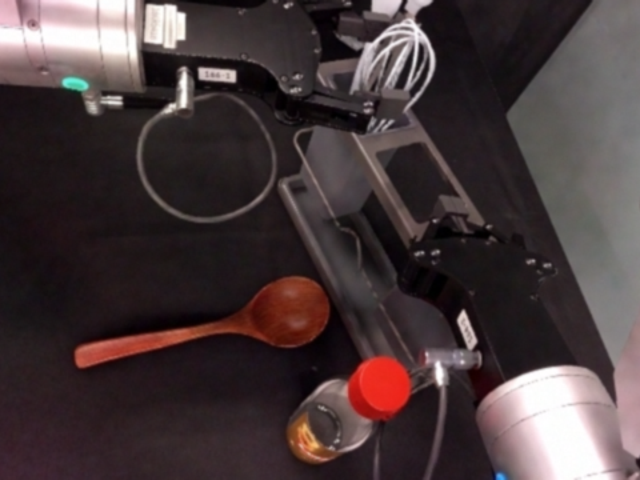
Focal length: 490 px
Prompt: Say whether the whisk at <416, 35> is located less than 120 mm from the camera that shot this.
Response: no

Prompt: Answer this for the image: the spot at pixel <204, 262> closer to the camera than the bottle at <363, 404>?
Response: no

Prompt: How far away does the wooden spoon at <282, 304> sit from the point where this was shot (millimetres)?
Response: 436

